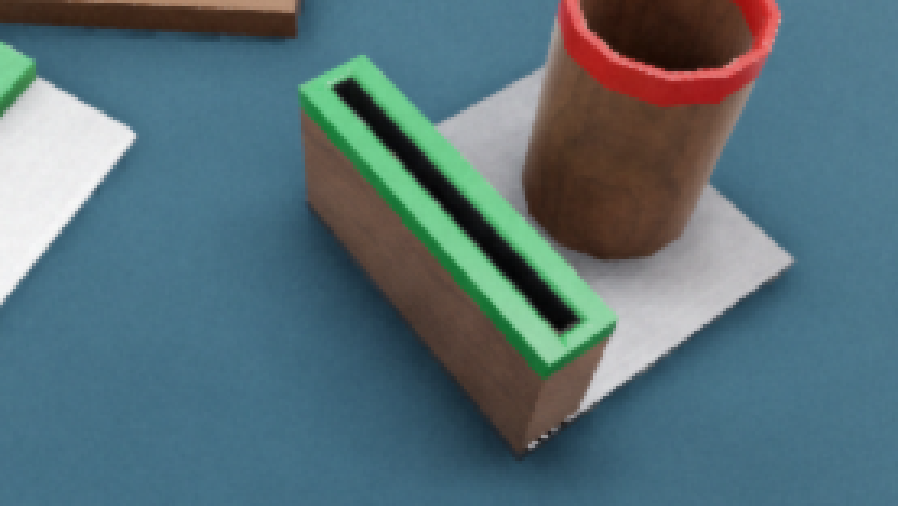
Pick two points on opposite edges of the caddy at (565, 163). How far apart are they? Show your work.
Actual size ≈ 14.2 cm
Endpoints: (379, 296), (777, 12)
Size in pixels = √((777 - 379)² + (296 - 12)²) = 489 px
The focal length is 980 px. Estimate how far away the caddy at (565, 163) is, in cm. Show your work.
Depth = focal length · actual size / size in pixels = 980 · 14.2 / 489 = 28.5 cm
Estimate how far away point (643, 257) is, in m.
0.326
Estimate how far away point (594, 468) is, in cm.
29.2
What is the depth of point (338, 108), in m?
0.287
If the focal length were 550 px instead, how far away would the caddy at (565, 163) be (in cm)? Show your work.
Depth = focal length · actual size / size in pixels = 550 · 14.2 / 489 = 16.0 cm
